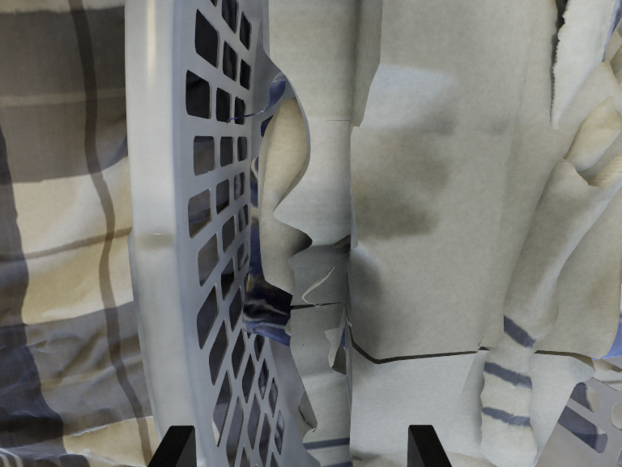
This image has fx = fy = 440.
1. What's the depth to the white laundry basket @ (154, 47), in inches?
Maybe 7.5 inches.
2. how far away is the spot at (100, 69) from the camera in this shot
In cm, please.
That's 40.7 centimetres.
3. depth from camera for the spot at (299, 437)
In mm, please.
The depth is 494 millimetres.
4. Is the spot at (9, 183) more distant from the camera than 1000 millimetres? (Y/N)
N
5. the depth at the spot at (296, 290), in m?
0.262 metres.
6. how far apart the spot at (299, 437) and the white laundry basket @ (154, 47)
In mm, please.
That's roughly 438 millimetres.
